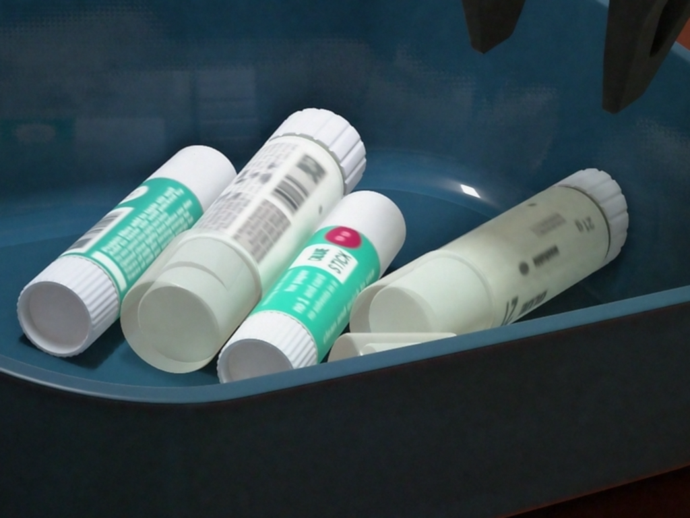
(1) quick q: the spot at (x=511, y=38) farther from cam than the spot at (x=116, y=318)? Write 1 for yes and 0 for no.
Solution: 1
(2) nearer the camera? the spot at (x=504, y=131) or the spot at (x=217, y=370)
Solution: the spot at (x=217, y=370)
(3) Say the depth of the white glue stick at (x=531, y=268). Measure in m. No need to be exact.
Solution: 0.61 meters
(4) Distance of the spot at (x=446, y=400) from the lens, in m? No need to be exact.
Solution: 0.51 meters
(5) Could you estimate how far the spot at (x=197, y=423) is from the camera, in m? No need to be exact.
Solution: 0.47 meters
(6) Are the camera and the spot at (x=329, y=76) separated by more than 0.51 meters? Write 1 for yes and 0 for no.
Solution: 1
